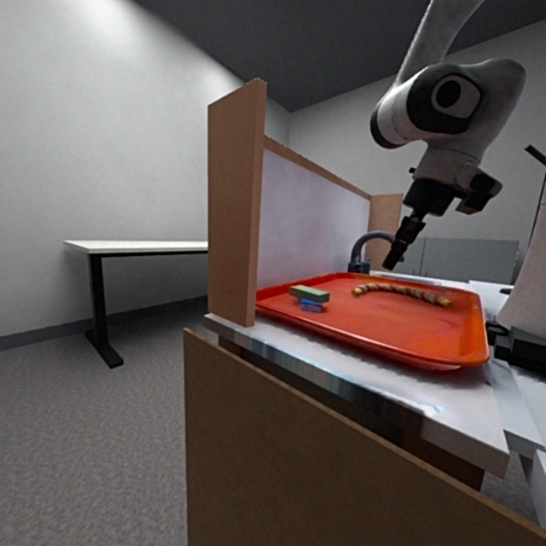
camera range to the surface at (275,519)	23.3 centimeters.
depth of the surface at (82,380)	127.5 centimeters.
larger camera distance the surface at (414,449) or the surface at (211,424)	The surface at (211,424).
